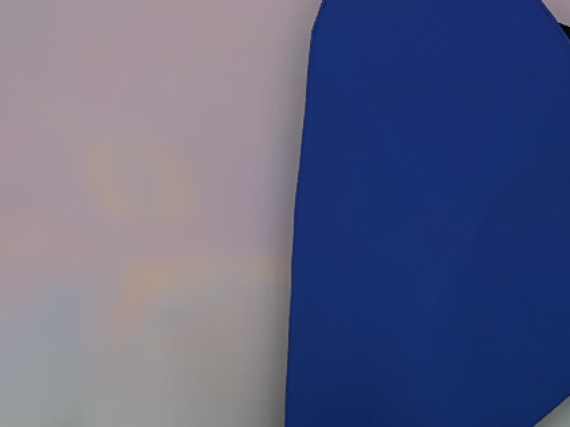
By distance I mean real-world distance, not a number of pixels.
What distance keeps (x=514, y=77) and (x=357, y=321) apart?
6.5 centimetres

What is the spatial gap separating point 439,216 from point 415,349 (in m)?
0.028

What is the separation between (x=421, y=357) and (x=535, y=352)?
0.025 meters

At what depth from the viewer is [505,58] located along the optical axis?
0.160m

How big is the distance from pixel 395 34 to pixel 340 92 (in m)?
0.019

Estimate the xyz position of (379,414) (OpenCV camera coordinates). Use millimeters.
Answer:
(20, 42, 150)

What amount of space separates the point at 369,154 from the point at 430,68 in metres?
0.024

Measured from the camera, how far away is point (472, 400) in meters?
0.149

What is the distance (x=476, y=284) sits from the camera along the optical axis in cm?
14.7

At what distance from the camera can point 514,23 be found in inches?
6.48

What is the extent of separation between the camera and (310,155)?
0.166m

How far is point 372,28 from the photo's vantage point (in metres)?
0.168

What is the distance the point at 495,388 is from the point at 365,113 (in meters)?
0.066

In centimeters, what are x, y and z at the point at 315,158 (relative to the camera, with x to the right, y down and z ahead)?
(0.7, -1.3, 16.5)

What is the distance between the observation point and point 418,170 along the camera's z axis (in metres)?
0.153

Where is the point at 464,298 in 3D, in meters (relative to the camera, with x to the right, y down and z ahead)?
(0.037, 0.018, 0.147)

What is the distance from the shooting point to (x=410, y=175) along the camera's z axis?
15.4 cm

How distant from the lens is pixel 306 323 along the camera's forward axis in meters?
0.159
